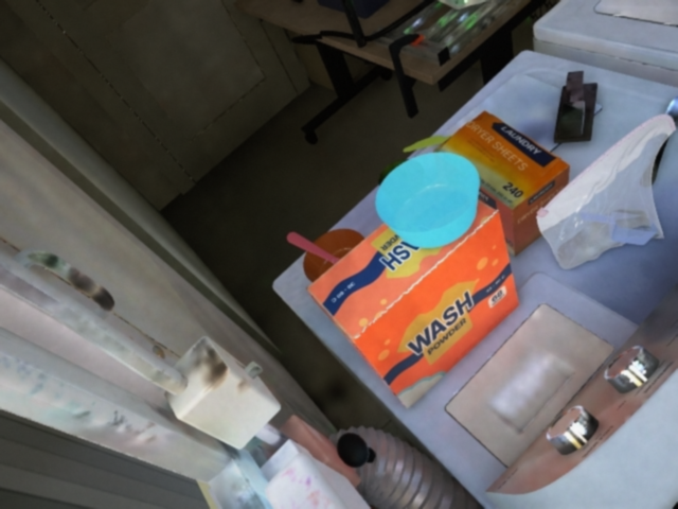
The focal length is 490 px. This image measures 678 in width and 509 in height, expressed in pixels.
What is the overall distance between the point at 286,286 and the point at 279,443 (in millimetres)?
379

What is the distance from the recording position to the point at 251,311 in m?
2.118

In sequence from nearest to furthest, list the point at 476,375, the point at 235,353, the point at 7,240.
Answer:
the point at 7,240 < the point at 476,375 < the point at 235,353

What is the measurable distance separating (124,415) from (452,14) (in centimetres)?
136.5

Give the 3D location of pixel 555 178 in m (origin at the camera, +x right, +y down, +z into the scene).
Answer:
(0.301, -0.105, 0.677)

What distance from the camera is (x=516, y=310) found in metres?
0.710

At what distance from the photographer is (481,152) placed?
0.718 metres

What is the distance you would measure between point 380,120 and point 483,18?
4.073 feet

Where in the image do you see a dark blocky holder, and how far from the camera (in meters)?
(567, 123), 0.814 meters

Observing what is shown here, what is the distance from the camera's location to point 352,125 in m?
2.593

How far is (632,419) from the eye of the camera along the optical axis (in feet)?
1.457

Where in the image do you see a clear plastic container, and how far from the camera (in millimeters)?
(600, 197), 642 millimeters

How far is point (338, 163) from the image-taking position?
245.9cm

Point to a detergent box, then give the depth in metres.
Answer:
(418,315), 0.575 metres

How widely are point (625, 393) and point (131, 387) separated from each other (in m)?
0.474

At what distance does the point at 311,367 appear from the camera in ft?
6.069

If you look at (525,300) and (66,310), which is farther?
(525,300)

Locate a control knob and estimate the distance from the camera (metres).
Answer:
[624, 378], 0.493 metres

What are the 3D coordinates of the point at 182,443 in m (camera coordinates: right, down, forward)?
(-0.137, 0.165, 0.426)

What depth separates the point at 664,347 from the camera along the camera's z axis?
514mm

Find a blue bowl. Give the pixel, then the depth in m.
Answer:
[430, 190], 0.609 m

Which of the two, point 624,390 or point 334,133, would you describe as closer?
point 624,390
